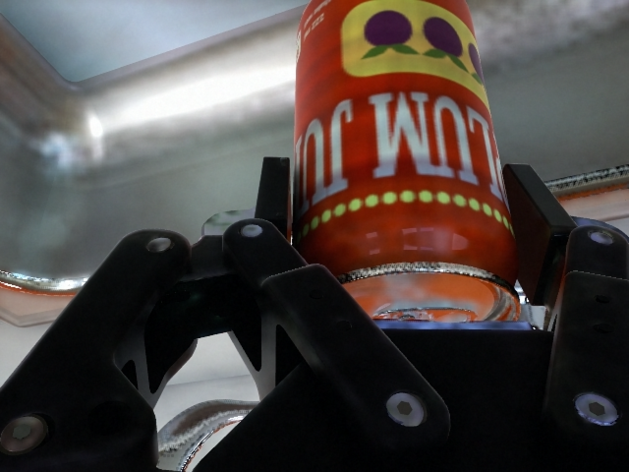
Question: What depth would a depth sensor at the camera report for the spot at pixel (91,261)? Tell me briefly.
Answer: Roughly 34.1cm.

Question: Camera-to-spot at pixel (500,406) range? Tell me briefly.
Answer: Close to 8.8cm.

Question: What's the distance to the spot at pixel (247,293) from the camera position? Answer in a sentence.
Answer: The depth is 12.5cm.

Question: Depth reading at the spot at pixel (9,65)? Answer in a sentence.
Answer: The spot at pixel (9,65) sits about 33.7cm away.

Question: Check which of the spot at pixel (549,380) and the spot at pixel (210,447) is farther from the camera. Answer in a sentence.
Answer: The spot at pixel (210,447) is the farther one.

